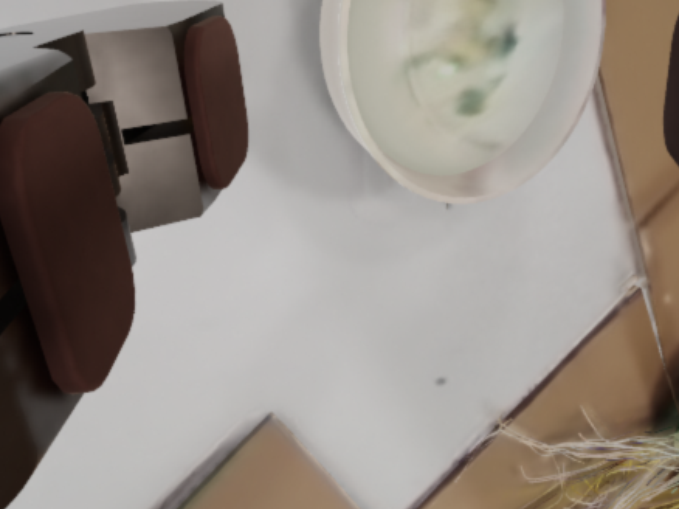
Estimate the distance from the camera to the spot at (20, 472).
Answer: 67 mm
Give me the depth of the spot at (324, 498).
Answer: 319 mm
What distance is the spot at (87, 245) from the camera at?
Answer: 76 mm
